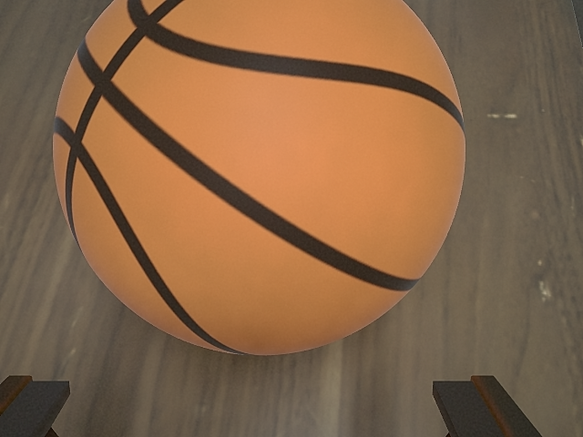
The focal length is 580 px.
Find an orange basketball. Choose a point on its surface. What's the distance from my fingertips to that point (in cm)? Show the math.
Where the fingertips would meet: at (254, 402), depth ≈ 12.3 cm
Orange basketball: at (225, 208), depth ≈ 11.9 cm
Forward = object depth − fingertip depth = 11.9 − 12.3 = -0.4 cm
Right of the fingertips ≈ -0.6 cm
Down from the fingertips ≈ -4.1 cm
Total distance = √(forward² + right² + down²) = √((-0.4)² + (-0.6)² + (-4.1)²) = 4.2 cm
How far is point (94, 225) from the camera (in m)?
0.14
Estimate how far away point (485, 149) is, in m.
0.25
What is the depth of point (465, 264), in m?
0.22
